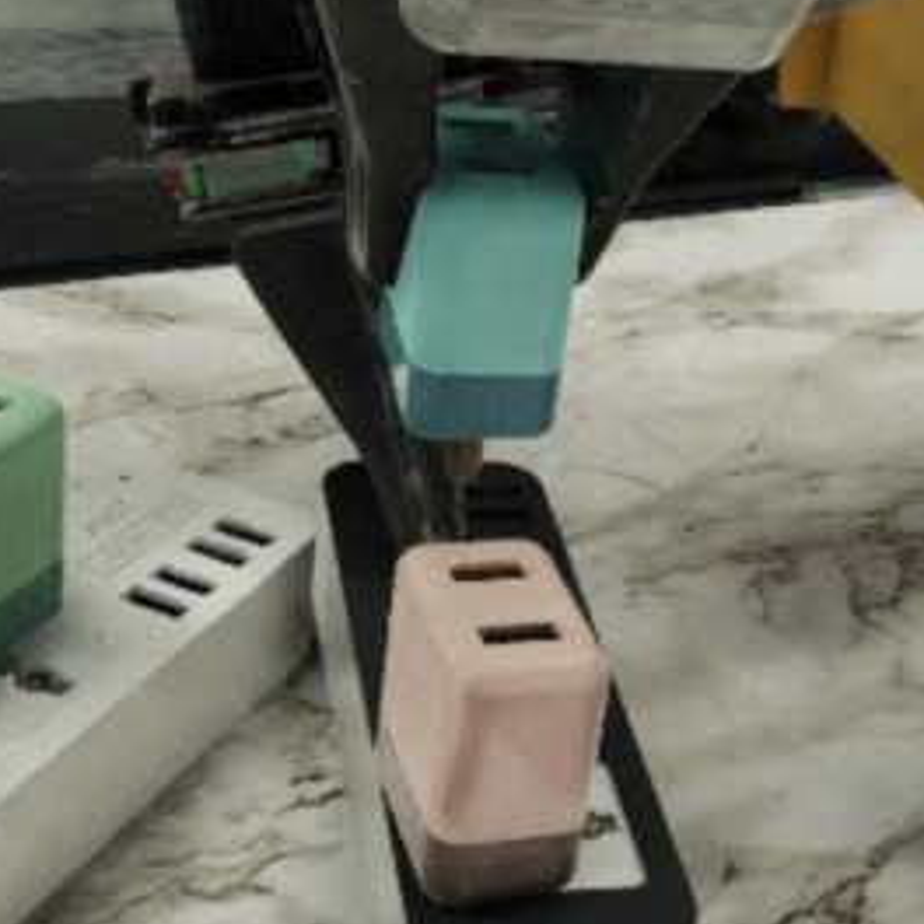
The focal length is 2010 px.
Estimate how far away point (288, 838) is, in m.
0.382
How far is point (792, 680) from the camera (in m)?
0.458
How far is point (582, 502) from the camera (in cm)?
51.1
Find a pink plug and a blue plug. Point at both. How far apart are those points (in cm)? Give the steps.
Pink plug: at (467, 698), depth ≈ 30.6 cm
Blue plug: at (509, 176), depth ≈ 32.7 cm
Gap in the image plane ≈ 8.2 cm
Depth gap = 32.7 − 30.6 = 2.1 cm
Total distance = √(gap in the image plane² + depth gap²) = √(8.2² + 2.1²) = 8.5 cm
